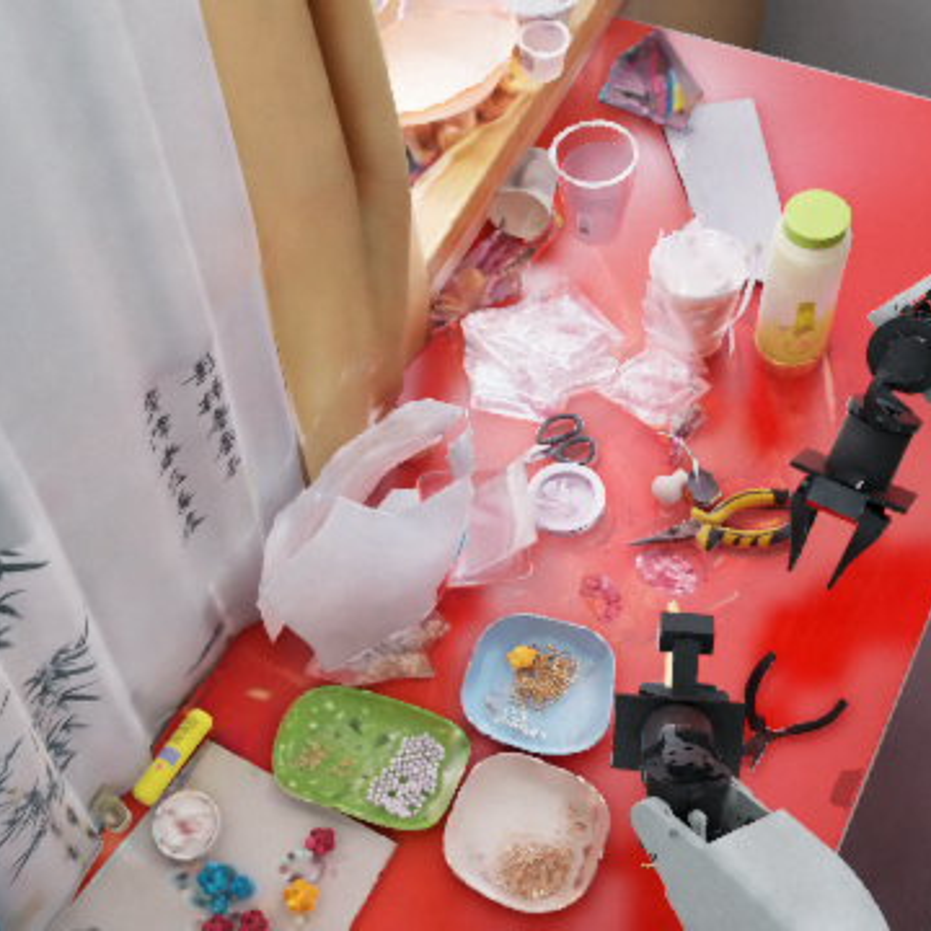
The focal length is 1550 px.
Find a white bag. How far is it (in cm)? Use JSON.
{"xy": [402, 572], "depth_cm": 144.8}
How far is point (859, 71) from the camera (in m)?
2.697
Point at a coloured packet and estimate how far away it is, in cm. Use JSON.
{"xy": [660, 73], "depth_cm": 184.1}
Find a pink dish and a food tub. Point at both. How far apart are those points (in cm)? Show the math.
Pink dish: at (477, 831), depth ~ 140.5 cm
Food tub: at (694, 254), depth ~ 155.6 cm
Offset across the image ~ 59.2 cm
Depth offset = 155.6 - 140.5 = 15.1 cm
Distance = sqrt(offset across the image**2 + depth offset**2) = sqrt(59.2**2 + 15.1**2) = 61.1 cm
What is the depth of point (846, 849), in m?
2.074
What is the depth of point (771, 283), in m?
1.529
